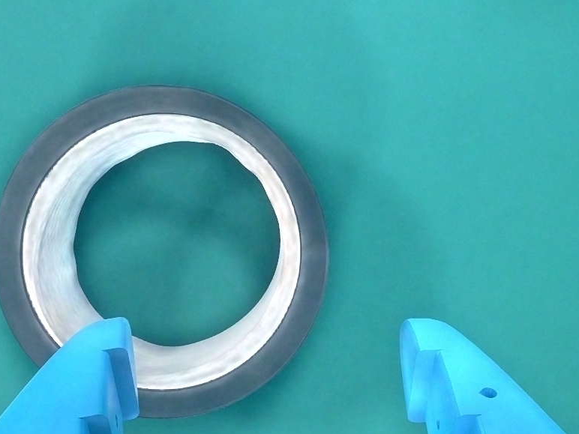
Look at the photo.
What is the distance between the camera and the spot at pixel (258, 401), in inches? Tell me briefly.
The distance between the lens and the spot at pixel (258, 401) is 5.1 inches.
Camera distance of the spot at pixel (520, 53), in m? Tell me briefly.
In camera coordinates, the spot at pixel (520, 53) has a depth of 0.126 meters.
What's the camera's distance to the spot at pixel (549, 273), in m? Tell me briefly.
The depth of the spot at pixel (549, 273) is 0.129 meters.
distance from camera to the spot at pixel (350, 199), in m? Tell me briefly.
Measured from the camera, the spot at pixel (350, 199) is 0.128 meters away.
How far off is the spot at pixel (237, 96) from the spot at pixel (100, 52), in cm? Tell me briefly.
From the spot at pixel (100, 52) to the spot at pixel (237, 96) it is 2.6 centimeters.
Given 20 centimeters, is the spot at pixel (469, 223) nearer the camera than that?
Yep
